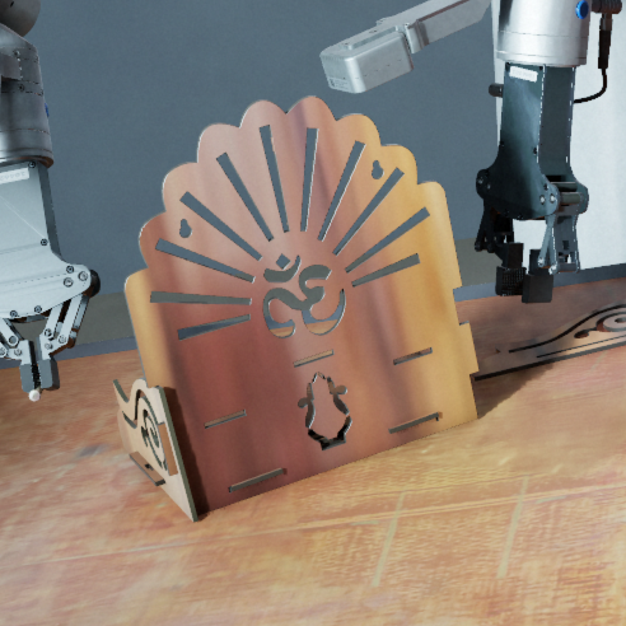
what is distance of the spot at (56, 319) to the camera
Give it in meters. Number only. 1.40
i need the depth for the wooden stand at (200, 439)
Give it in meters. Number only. 1.26
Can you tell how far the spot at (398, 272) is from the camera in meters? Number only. 1.28
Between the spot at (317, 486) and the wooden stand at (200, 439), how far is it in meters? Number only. 0.07
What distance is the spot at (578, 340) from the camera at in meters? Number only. 1.40
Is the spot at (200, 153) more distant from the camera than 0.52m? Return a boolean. True
